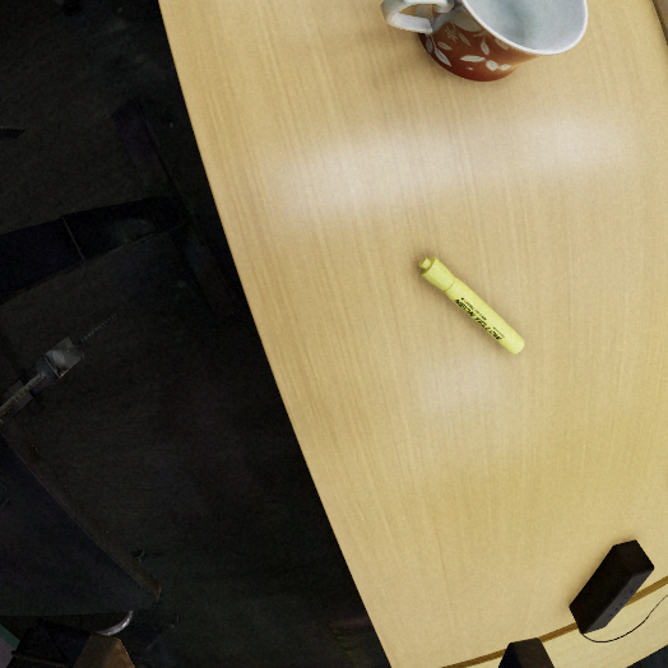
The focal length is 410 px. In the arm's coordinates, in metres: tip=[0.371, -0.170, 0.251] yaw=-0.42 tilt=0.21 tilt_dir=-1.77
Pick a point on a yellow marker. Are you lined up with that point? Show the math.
Yellow marker: pixel (483, 314)
Where the gripper would land: (309, 306)
Gap right in the image ≈ 0.141 m
Gap up in the image ≈ -0.001 m
Image right, in the arm's axes = (cos(yaw), sin(yaw)) = (cos(-0.42), sin(-0.42)) = (0.913, -0.408)
Image up, in the arm's axes = (-sin(yaw), cos(yaw)) = (0.408, 0.913)
Move = gap right × image right + gap up × image up = 0.141 × (0.913, -0.408) + (-0.001) × (0.408, 0.913) = (0.128, -0.058) m
Goal = tip + move = (0.371, -0.170) + (0.128, -0.058) = (0.499, -0.228) m
Length of the move = √(0.128² + (-0.058)²) = 0.141 m
Lined up (within 0.02 m)? 0.141 ≥ 0.02, so no
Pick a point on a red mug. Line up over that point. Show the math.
Red mug: pixel (479, 23)
Where the gripper would land: (309, 306)
Gap right in the image ≈ 0.096 m
Gap up in the image ≈ 0.199 m
Image right, in the arm's axes = (cos(yaw), sin(yaw)) = (cos(-0.42), sin(-0.42)) = (0.913, -0.408)
Image up, in the arm's axes = (-sin(yaw), cos(yaw)) = (0.408, 0.913)
Move = gap right × image right + gap up × image up = 0.096 × (0.913, -0.408) + 0.199 × (0.408, 0.913) = (0.169, 0.143) m
Goal = tip + move = (0.371, -0.170) + (0.169, 0.143) = (0.540, -0.027) m
Length of the move = √(0.169² + 0.143²) = 0.221 m
Lined up before moving (within 0.02 m)? 0.221 ≥ 0.02, so no
